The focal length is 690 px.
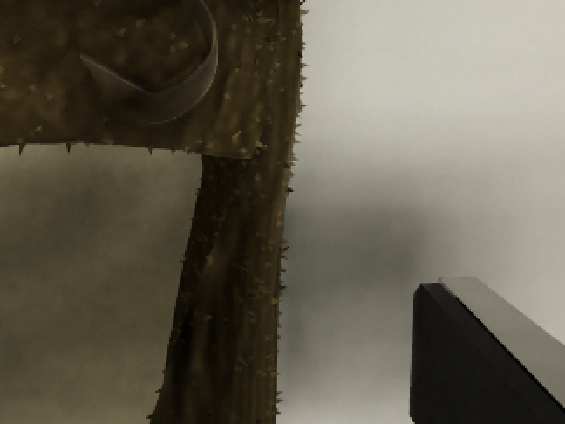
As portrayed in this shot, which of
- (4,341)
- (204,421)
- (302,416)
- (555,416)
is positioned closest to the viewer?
(555,416)

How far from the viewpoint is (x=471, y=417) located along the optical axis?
0.201 ft

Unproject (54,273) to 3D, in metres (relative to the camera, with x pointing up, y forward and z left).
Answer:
(-0.012, 0.127, 0.043)

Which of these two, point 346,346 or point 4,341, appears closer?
point 4,341

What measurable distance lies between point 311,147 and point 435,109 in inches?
1.13

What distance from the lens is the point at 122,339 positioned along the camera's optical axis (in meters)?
0.13

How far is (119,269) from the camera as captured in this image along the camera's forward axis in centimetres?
12.9

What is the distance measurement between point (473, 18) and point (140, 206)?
0.09 metres

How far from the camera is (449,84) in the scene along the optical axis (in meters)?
0.16

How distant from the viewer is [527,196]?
0.16 meters

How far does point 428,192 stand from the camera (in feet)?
0.52

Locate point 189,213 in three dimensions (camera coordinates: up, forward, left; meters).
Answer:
(0.000, 0.135, 0.019)

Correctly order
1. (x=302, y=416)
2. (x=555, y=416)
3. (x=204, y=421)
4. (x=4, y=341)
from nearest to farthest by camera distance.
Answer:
(x=555, y=416), (x=204, y=421), (x=4, y=341), (x=302, y=416)

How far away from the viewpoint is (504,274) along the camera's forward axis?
15.7cm

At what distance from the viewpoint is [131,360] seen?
5.01 inches

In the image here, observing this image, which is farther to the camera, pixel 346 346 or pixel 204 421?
pixel 346 346

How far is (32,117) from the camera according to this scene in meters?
0.08

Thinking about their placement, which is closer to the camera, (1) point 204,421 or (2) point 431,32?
(1) point 204,421

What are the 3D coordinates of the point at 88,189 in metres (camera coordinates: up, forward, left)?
(0.005, 0.133, 0.039)

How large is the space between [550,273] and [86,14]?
11.7cm

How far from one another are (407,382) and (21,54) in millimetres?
110

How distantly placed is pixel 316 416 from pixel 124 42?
9.9 cm
